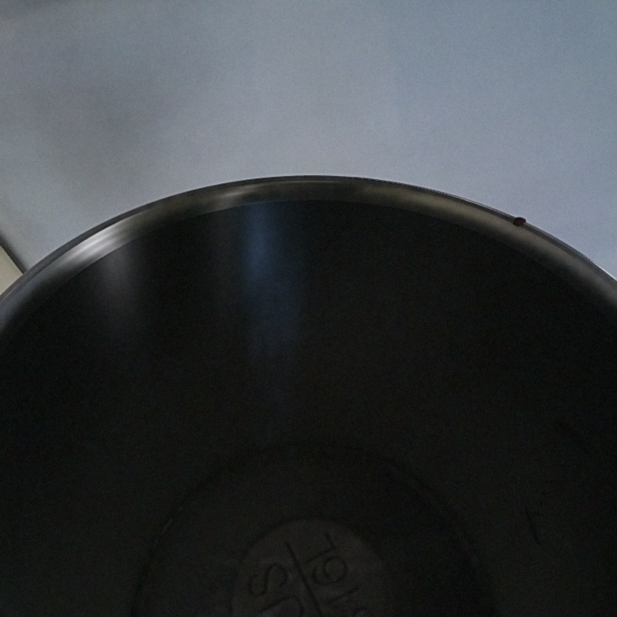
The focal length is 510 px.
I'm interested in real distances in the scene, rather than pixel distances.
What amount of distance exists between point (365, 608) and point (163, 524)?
4.9 cm

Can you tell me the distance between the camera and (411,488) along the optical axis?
0.129 meters

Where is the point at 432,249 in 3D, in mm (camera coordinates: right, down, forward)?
(22, -11, 92)

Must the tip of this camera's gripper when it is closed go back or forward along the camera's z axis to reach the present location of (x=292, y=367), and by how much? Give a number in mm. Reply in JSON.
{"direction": "forward", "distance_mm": 27}

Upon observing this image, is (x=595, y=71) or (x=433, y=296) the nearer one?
(x=433, y=296)

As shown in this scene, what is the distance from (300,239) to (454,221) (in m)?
0.029

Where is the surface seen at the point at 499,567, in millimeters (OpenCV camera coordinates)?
(39, 53, 104)

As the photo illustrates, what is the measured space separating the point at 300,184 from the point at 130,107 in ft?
0.759

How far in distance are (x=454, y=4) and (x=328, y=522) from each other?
0.824 ft

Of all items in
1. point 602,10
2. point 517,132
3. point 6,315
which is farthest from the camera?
point 517,132

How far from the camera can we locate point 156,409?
0.103 metres

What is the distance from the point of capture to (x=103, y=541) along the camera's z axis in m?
0.092

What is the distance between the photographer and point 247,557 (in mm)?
115

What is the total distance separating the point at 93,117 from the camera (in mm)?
285

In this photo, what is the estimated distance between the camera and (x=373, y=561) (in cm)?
11.5

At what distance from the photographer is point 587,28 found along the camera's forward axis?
0.263m

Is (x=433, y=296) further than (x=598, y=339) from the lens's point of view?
Yes

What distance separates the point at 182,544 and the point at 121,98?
245mm

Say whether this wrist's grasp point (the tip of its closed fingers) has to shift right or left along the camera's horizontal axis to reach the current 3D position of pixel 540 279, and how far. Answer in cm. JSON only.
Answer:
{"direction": "right", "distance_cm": 3.5}

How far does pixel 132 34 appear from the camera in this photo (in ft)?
0.849

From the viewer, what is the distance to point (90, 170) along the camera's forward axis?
0.306m

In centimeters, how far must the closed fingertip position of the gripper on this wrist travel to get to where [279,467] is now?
4.6

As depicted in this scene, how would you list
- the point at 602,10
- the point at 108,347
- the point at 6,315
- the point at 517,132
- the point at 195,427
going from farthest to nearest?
1. the point at 517,132
2. the point at 602,10
3. the point at 195,427
4. the point at 108,347
5. the point at 6,315

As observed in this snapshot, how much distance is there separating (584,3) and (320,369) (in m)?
0.254

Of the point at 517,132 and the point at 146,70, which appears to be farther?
the point at 517,132

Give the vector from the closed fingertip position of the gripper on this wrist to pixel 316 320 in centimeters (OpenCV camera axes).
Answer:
(0.1, -2.1, 1.9)

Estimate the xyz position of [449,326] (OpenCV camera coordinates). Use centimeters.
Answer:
(2.7, 0.3, 9.9)
